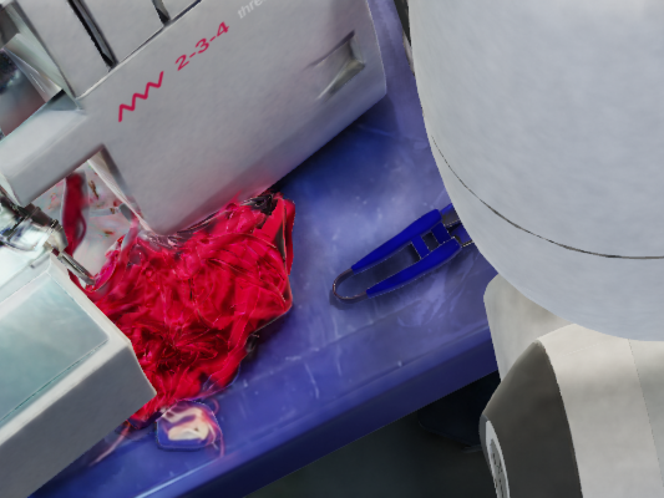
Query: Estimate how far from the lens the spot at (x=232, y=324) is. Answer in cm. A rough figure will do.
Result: 115 cm
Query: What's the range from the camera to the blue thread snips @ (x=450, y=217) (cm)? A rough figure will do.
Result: 118 cm
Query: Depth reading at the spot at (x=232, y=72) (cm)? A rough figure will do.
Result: 109 cm
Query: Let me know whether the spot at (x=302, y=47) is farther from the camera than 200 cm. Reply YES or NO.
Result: NO
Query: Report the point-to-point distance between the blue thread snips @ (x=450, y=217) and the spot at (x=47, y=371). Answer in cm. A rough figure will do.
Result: 22 cm
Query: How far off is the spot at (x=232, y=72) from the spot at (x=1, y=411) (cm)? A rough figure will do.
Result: 17 cm
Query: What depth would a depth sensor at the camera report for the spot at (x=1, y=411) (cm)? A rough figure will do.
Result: 105 cm
